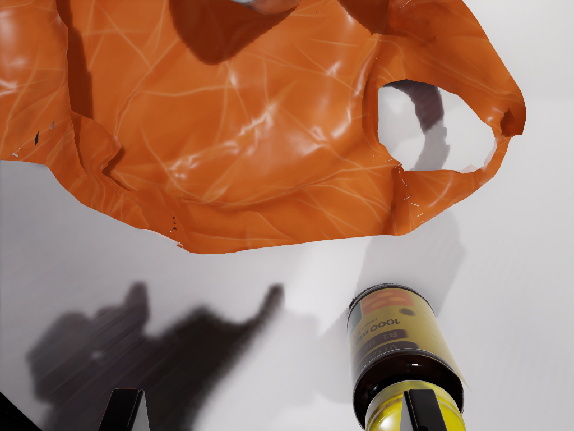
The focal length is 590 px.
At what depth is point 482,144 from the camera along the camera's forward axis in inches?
12.19

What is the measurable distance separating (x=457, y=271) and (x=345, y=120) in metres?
0.11

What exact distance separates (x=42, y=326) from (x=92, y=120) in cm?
16.3

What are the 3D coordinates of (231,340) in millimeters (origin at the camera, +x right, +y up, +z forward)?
(-33, -74, 352)

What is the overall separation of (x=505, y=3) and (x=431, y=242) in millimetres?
127

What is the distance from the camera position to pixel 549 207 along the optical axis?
0.32 meters

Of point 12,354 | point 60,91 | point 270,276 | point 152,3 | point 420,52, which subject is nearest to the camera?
point 60,91

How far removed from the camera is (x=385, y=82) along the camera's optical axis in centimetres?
28.2

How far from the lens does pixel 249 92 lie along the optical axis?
30.6 centimetres

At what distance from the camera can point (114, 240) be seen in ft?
1.11

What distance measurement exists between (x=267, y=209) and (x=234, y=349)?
0.10 metres

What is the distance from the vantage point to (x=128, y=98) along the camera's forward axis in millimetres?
313

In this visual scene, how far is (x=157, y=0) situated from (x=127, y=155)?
81 millimetres

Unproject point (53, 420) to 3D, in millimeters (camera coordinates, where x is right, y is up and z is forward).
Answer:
(-148, -130, 376)

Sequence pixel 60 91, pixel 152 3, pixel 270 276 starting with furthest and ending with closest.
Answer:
pixel 270 276 → pixel 152 3 → pixel 60 91

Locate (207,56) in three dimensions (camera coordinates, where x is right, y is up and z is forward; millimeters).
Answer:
(-41, 81, 304)

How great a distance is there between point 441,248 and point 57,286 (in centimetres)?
22.2

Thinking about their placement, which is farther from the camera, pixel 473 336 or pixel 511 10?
pixel 473 336

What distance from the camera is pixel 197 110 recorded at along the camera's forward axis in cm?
30.7

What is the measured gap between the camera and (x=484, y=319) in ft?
1.11

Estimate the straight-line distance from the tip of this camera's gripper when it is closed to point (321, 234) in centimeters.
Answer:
13.9

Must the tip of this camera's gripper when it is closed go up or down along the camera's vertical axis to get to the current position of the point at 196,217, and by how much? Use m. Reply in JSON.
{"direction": "up", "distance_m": 0.047}

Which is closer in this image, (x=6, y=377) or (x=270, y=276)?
(x=270, y=276)

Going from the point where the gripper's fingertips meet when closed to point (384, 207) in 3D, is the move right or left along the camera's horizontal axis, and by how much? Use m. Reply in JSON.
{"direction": "right", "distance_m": 0.049}

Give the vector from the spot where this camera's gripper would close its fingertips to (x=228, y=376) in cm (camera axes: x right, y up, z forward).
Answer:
(-3.2, -5.0, 20.9)

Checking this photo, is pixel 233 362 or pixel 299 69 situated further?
pixel 233 362

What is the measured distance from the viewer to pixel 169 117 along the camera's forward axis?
0.31 metres
